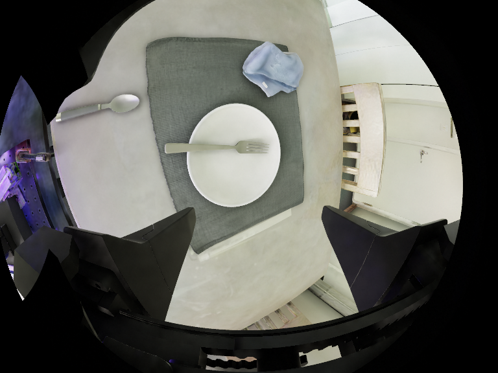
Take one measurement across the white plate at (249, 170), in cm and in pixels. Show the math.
Real span ~ 19.5 cm
Edges: (233, 103), (233, 206)
Span in pixels = 206 - 103 = 103 px
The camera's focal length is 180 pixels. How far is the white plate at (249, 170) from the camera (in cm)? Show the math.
Distance from the camera = focal length * real span / span in pixels = 180 * 19.5 / 103 = 34.1 cm
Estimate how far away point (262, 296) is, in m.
0.524
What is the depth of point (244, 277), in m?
0.450
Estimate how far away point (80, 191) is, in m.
0.203
